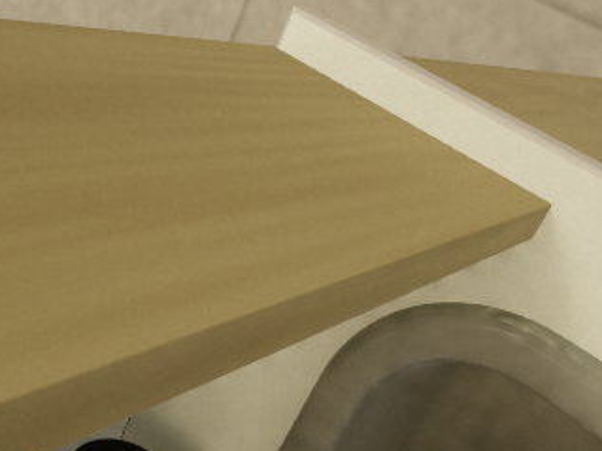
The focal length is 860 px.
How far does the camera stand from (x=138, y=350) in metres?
0.07

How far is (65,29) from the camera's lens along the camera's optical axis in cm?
15.5

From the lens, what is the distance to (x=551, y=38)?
0.85 m

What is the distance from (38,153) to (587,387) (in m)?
0.13

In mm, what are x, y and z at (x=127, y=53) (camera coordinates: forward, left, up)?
(158, 32, 32)

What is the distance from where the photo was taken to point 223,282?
9.3 cm

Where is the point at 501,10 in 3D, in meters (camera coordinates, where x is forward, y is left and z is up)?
(0.874, -0.195, 0.212)

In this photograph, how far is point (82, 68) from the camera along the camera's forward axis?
138 mm

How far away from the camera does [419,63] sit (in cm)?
28.9

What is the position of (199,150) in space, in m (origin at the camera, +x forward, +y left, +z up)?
(0.127, 0.015, 0.011)

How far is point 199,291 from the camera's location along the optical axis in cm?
8.9

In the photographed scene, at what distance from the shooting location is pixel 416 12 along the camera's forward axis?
91.7 centimetres

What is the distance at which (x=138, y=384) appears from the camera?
7.7 cm
